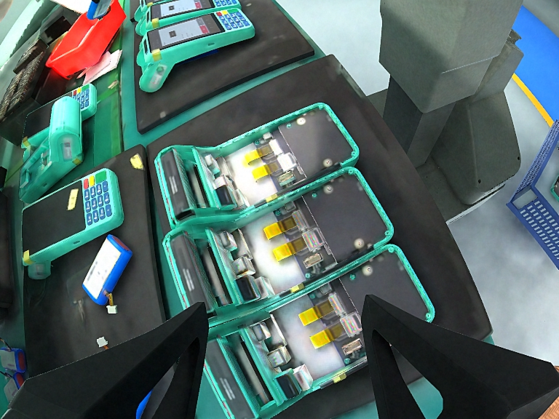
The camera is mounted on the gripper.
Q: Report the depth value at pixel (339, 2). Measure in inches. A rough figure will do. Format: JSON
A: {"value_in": 58}
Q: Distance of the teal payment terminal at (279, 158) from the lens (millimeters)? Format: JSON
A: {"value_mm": 262}
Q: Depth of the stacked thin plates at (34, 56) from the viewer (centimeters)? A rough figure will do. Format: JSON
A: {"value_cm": 41}
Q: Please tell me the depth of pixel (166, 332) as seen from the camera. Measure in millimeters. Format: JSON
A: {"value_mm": 71}
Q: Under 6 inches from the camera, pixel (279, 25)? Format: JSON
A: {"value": false}
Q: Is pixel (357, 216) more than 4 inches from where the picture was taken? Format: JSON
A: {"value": true}
